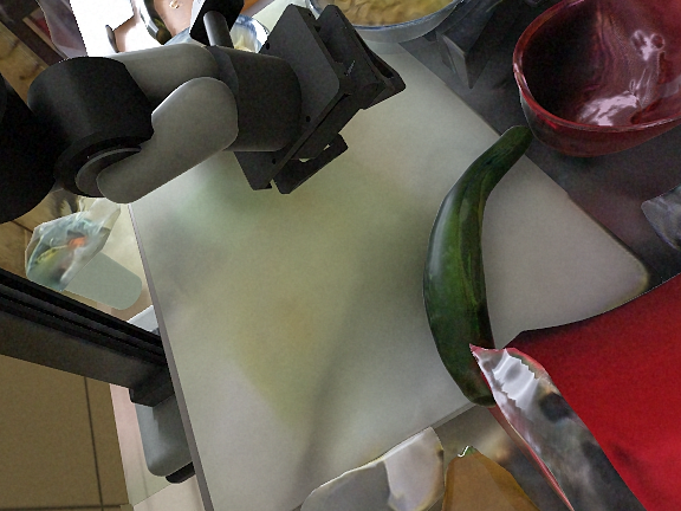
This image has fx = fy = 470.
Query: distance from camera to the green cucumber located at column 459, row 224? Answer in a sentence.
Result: From the viewpoint of this photo, the green cucumber located at column 459, row 224 is 413 millimetres away.
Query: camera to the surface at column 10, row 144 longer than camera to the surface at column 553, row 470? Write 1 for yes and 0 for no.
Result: 0
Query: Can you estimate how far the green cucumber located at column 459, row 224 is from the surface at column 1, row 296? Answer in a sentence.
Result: The distance from the surface at column 1, row 296 to the green cucumber located at column 459, row 224 is 812 millimetres.
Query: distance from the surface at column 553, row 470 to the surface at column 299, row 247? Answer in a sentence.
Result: A straight line from the surface at column 553, row 470 to the surface at column 299, row 247 would be 323 millimetres long.
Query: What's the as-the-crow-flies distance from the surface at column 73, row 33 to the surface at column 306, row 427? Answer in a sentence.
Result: Going straight from the surface at column 73, row 33 to the surface at column 306, row 427 covers 1843 millimetres.
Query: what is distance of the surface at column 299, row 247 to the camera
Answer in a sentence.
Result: From the viewpoint of this photo, the surface at column 299, row 247 is 511 millimetres away.
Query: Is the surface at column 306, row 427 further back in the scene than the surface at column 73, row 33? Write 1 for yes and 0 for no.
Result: 0
